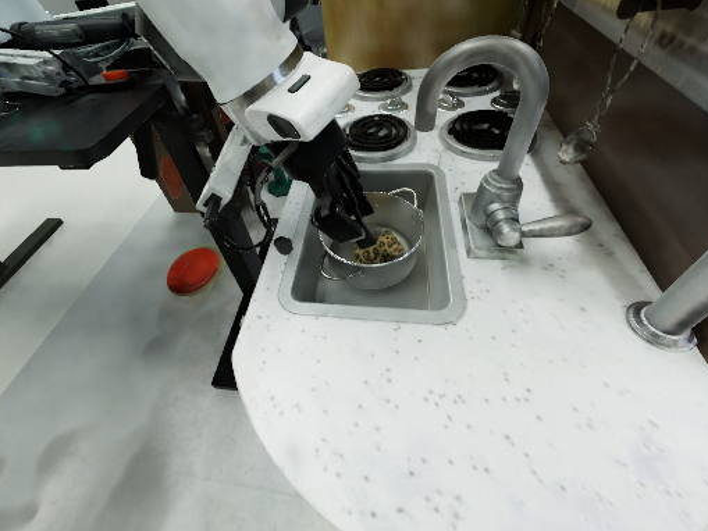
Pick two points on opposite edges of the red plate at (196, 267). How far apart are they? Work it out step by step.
True size ≈ 17.9 cm
Edges: (172, 290), (212, 250)
Size in the image = √((212 - 172)² + (290 - 250)²) = 57 px
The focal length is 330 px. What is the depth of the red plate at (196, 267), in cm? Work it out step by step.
Distance = focal length · true size / size in the image = 330 · 17.9 / 57 = 103.6 cm
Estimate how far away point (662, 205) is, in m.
0.30
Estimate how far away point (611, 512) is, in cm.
20.5
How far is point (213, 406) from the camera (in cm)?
83.0
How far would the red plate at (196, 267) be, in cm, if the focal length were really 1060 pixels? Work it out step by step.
Distance = focal length · true size / size in the image = 1060 · 17.9 / 57 = 332.9 cm
